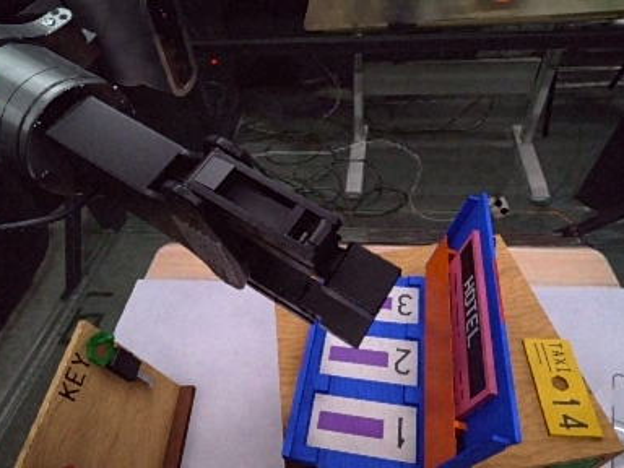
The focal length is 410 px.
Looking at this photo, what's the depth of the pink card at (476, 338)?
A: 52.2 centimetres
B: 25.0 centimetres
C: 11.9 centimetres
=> B
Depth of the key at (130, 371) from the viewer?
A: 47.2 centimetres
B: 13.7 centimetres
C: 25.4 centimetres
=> A
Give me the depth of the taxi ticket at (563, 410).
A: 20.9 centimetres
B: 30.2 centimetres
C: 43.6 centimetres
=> B
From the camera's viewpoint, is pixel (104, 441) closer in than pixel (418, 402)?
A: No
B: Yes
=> A
